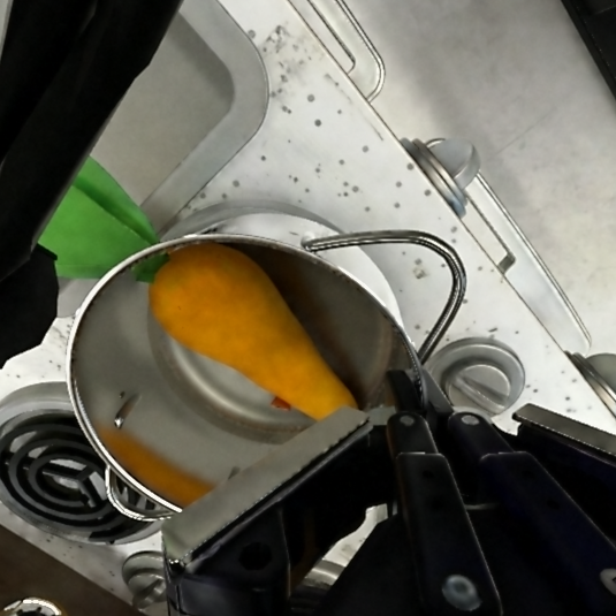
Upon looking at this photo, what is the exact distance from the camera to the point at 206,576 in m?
0.07

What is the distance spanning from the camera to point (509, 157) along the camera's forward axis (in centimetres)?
67.4

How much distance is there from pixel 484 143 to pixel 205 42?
0.64m

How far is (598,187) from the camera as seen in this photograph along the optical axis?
2.219 ft

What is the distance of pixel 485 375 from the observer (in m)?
0.21

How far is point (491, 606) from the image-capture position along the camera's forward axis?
62 millimetres

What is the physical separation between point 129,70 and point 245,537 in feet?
0.26

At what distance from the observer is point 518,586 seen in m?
0.07

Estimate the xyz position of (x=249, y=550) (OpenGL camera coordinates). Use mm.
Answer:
(-9, -44, -80)

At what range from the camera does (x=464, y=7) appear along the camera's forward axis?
0.58 metres

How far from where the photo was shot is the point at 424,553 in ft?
0.23

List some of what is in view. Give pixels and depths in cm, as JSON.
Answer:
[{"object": "hob knob", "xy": [468, 387], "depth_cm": 20.8}, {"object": "orange carrot", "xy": [258, 322], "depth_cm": 16.1}, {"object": "oven knob", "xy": [462, 159], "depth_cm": 21.3}]

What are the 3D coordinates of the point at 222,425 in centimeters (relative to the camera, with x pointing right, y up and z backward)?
(-4.0, -5.7, -21.9)
